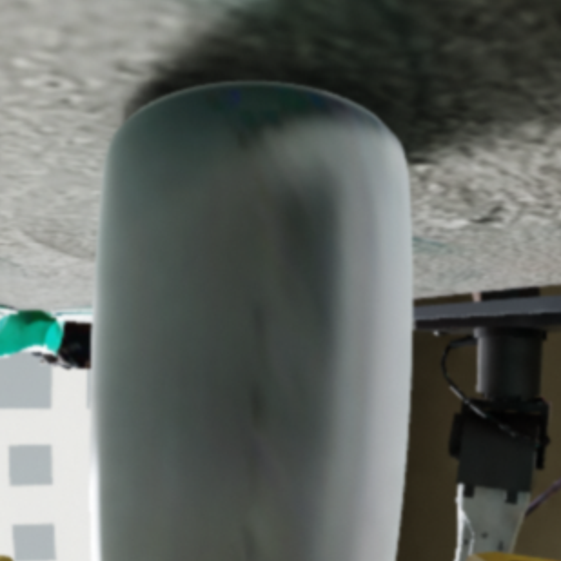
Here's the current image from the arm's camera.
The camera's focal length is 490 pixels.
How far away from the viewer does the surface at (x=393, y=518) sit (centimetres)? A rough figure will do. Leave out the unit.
9
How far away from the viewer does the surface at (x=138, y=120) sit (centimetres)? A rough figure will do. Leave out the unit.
9
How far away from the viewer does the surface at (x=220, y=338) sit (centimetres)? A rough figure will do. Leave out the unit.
8
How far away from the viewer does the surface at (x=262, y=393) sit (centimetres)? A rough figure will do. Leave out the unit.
8
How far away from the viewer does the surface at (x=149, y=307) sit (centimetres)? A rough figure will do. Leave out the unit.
8
